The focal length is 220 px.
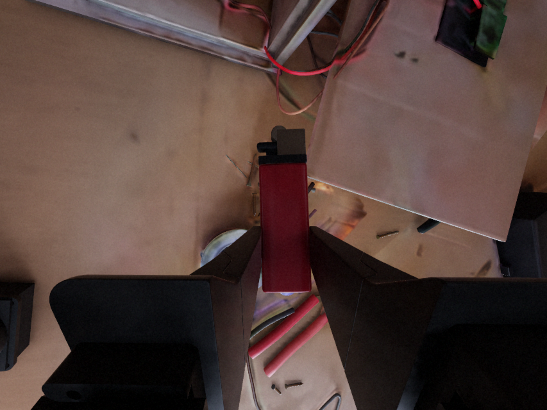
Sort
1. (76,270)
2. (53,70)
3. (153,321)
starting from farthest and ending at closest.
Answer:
1. (76,270)
2. (53,70)
3. (153,321)

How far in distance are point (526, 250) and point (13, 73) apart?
66.4 cm

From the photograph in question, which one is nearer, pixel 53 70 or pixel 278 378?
pixel 53 70

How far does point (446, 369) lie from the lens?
0.041 m

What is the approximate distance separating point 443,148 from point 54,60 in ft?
1.147

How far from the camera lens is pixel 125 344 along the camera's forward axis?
3.9cm

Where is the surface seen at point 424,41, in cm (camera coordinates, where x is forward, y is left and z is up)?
(20.6, -13.4, 14.6)

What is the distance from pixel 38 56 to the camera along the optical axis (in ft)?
0.530

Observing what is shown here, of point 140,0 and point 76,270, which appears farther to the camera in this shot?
point 76,270

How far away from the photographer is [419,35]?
0.668 feet

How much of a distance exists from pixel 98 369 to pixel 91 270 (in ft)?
0.724

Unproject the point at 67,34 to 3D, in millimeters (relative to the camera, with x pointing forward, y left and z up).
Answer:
(166, 168, 138)

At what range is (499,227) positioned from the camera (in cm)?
25.1

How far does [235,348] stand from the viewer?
0.057 m

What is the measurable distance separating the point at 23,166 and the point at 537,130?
56.4 centimetres

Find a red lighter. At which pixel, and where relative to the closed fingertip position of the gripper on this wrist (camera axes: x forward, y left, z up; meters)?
(277, 214), offset (-0.008, 0.002, 0.011)

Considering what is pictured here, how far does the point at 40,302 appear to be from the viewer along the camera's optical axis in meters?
0.187

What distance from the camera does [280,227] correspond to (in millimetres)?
104
